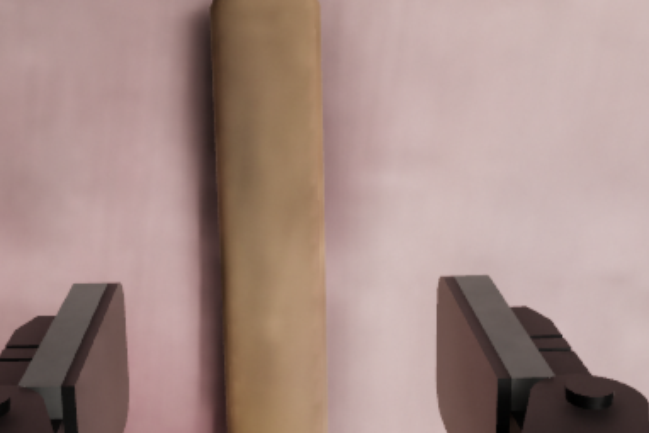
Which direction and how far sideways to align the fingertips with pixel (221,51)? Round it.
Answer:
0.01 m to the left
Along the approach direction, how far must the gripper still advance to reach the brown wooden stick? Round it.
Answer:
~0.02 m
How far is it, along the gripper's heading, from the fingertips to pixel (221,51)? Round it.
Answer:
~0.02 m
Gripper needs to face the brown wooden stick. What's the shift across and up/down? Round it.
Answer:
0.00 m to the right and 0.03 m up
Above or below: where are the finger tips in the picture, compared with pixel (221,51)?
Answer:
below
